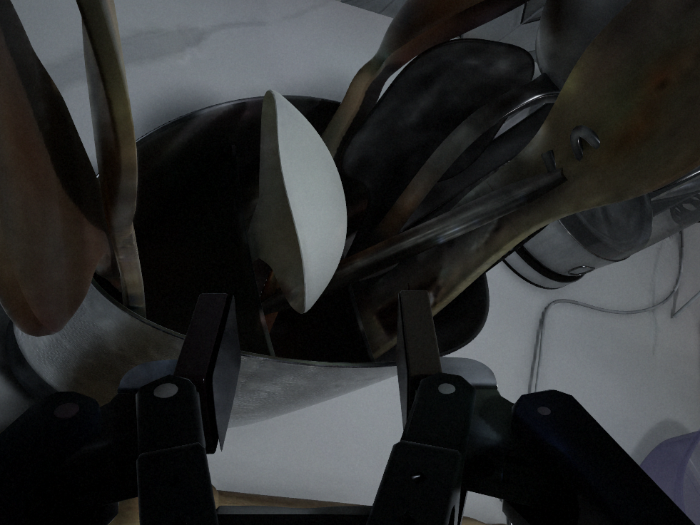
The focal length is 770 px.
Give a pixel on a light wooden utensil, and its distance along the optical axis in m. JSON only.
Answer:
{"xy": [103, 31], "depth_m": 0.114}

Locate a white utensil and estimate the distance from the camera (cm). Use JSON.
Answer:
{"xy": [296, 249], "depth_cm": 30.6}

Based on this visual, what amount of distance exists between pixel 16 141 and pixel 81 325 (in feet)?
0.526

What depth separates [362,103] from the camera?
30.6 centimetres

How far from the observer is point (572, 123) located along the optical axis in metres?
0.265

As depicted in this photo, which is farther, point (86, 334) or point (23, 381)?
point (23, 381)

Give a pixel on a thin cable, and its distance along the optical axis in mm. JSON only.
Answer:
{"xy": [633, 312], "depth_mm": 736}

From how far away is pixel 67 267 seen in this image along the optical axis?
15.6cm

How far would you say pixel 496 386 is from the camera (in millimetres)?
161

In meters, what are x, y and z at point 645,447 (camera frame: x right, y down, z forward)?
(0.258, 0.162, 0.669)

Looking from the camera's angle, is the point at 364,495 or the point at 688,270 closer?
the point at 364,495

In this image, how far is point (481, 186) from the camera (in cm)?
29.7

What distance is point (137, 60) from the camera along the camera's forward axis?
18.45 inches

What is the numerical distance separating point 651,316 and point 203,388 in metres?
0.687

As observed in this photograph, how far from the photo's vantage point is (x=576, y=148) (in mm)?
262

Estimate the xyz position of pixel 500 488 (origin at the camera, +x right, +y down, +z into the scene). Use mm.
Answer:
(30, 45, 152)

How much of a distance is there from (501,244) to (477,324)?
73mm

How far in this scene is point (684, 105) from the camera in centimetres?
23.3

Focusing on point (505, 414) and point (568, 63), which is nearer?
point (505, 414)

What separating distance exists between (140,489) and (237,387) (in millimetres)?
163
